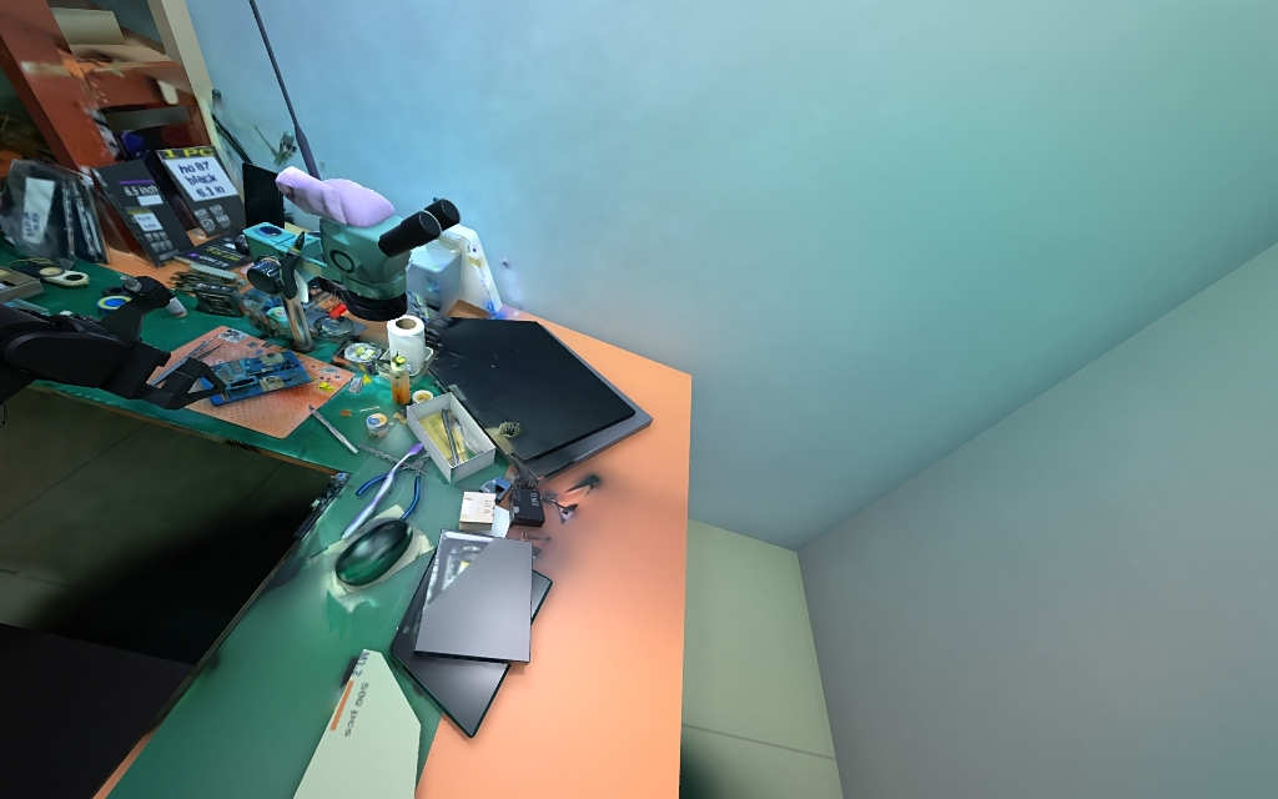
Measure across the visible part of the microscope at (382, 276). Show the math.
Real span ≈ 15.9 cm
Edge pixels: (374, 224), (390, 320)
Span in pixels = √((390 − 374)² + (320 − 224)²) = 97 px
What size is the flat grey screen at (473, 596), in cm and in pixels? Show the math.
Real span ≈ 14.4 cm
Edge pixels: (426, 591), (531, 602)
Span in pixels = √((531 − 426)² + (602 − 591)²) = 106 px
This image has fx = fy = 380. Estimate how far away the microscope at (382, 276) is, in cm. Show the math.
Distance = focal length × real span / span in pixels = 380 × 15.9 / 97 = 62.3 cm
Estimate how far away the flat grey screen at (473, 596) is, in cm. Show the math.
Distance = focal length × real span / span in pixels = 380 × 14.4 / 106 = 51.6 cm
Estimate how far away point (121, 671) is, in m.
0.724
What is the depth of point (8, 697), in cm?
66.3
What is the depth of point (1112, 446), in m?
0.898
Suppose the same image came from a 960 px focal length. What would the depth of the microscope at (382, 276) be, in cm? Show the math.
Distance = focal length × real span / span in pixels = 960 × 15.9 / 97 = 157.4 cm
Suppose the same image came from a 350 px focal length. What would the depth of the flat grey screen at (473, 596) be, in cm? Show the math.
Distance = focal length × real span / span in pixels = 350 × 14.4 / 106 = 47.5 cm
